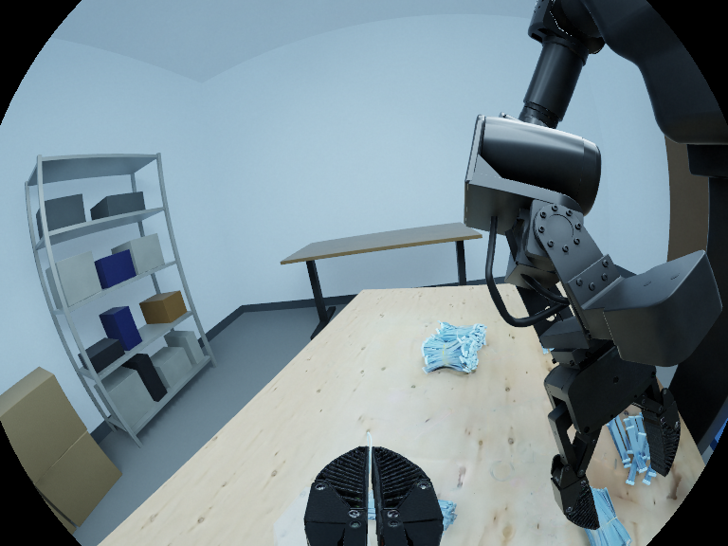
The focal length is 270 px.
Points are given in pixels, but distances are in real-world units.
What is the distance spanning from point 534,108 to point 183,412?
2.246m

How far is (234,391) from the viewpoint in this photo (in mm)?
1639

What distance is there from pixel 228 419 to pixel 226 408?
0.129 m

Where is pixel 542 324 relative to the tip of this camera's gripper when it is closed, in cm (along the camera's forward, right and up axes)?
(6.4, 15.7, 7.2)

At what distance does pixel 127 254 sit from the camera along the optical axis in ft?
4.221

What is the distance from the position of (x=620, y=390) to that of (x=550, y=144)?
0.193 meters

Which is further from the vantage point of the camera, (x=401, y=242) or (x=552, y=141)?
(x=401, y=242)

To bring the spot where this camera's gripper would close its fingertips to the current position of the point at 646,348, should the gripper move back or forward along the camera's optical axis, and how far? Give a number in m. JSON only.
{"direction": "back", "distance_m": 0.079}

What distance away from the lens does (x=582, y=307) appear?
0.384 feet

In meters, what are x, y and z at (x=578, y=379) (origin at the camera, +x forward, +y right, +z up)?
(0.129, 0.141, -0.070)

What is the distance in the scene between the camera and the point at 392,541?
2.42 inches

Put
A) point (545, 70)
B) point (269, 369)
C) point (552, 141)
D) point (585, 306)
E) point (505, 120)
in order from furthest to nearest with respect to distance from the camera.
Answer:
1. point (269, 369)
2. point (545, 70)
3. point (505, 120)
4. point (552, 141)
5. point (585, 306)

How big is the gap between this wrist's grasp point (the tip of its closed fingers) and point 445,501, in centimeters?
16.3

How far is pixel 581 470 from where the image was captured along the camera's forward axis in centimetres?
11.5

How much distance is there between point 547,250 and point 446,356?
15.03 inches

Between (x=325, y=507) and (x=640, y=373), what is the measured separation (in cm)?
21.5

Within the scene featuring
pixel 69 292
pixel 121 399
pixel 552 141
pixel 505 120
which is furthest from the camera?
pixel 121 399

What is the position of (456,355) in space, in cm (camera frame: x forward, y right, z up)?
(46.4, 17.0, -15.3)

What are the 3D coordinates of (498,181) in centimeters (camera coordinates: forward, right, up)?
(17.2, 9.7, 6.6)

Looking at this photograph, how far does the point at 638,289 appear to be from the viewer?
77 millimetres

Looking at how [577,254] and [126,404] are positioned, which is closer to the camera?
[577,254]

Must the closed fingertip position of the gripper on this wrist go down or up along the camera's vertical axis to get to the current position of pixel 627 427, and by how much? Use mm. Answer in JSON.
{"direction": "down", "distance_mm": 104}

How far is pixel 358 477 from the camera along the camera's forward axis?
0.107 metres

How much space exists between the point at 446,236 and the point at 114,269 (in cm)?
225.4

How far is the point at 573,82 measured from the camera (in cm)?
29.1

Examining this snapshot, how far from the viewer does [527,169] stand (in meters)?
0.179

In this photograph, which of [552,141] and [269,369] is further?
[269,369]
